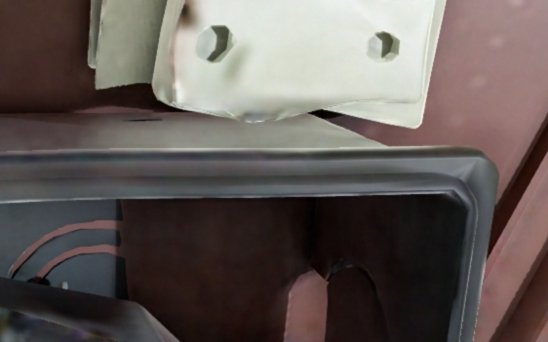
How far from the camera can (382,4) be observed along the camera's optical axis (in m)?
0.097

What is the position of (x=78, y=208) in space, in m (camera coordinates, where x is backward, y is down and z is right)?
(-0.126, 0.005, -0.025)

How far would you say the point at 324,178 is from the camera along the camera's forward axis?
0.090m

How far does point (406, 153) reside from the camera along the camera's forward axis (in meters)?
0.093

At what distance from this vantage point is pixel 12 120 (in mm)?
115

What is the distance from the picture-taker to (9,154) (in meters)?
0.083

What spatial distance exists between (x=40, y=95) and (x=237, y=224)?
31 millimetres

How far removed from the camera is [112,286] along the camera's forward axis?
13.0cm

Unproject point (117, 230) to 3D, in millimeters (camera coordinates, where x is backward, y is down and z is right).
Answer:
(-128, 8, -20)

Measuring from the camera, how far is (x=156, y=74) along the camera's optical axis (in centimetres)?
10.1

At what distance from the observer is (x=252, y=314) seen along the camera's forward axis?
137mm

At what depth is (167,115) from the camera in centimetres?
12.3

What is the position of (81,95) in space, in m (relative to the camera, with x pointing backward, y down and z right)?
(-0.122, -0.009, -0.024)

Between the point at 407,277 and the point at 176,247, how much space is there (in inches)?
1.43

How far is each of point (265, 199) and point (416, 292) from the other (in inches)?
1.31
